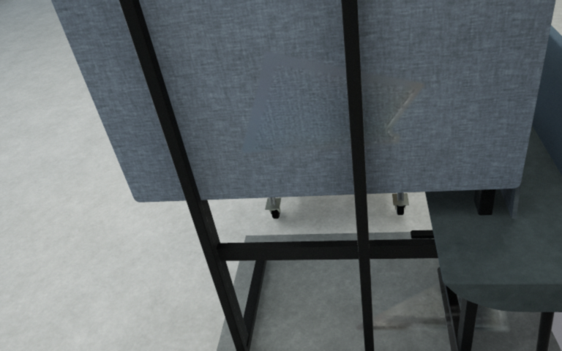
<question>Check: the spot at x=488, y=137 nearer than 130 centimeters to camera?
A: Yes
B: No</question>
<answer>A</answer>
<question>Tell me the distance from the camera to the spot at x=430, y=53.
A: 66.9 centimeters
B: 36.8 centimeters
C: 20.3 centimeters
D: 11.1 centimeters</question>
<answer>A</answer>
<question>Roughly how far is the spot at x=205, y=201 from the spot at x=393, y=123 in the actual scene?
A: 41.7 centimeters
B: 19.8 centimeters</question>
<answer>A</answer>
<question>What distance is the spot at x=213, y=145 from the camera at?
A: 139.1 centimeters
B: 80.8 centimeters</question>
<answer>B</answer>
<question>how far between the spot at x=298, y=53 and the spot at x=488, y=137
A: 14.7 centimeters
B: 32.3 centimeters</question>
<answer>B</answer>
